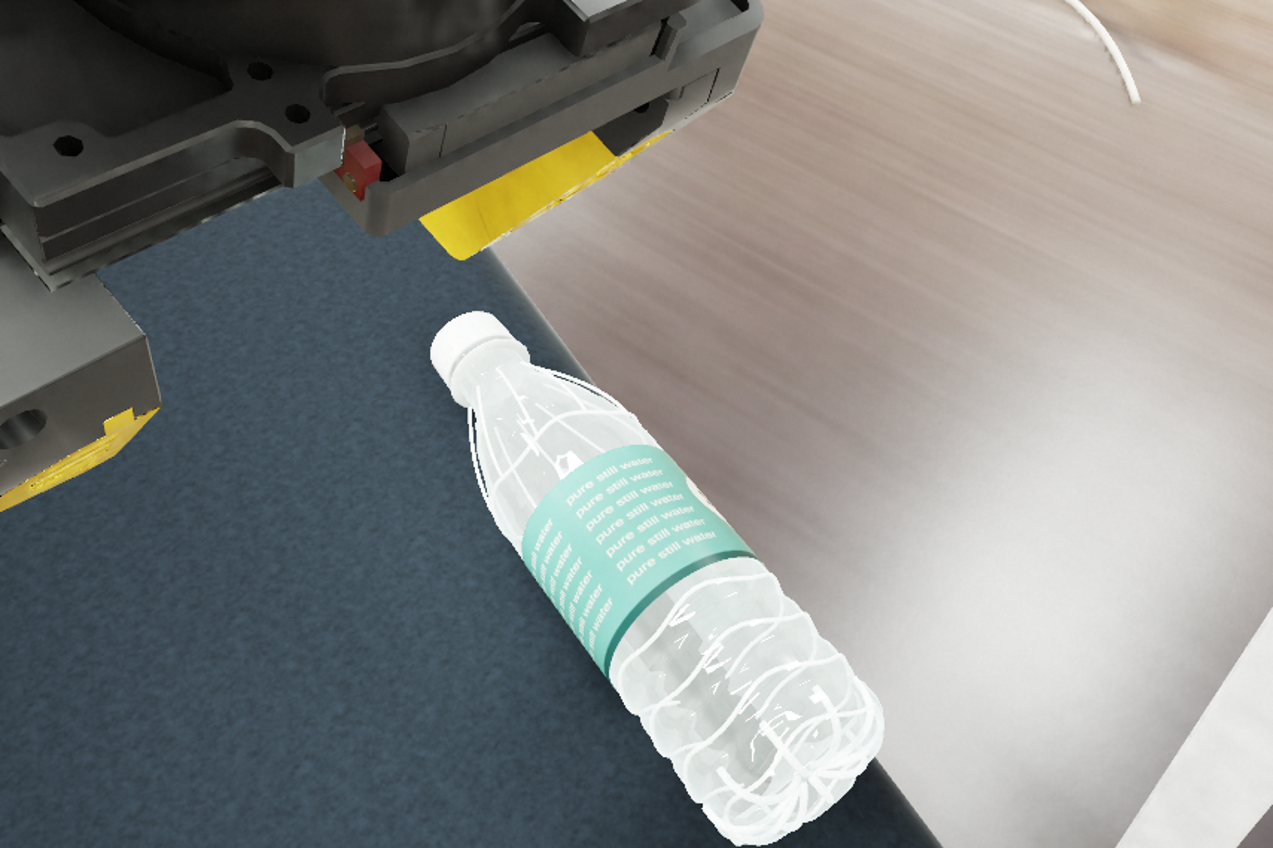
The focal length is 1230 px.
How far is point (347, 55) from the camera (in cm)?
12.8
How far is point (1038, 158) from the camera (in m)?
1.424
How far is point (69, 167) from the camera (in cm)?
11.3
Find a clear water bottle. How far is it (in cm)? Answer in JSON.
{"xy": [559, 505], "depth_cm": 39.1}
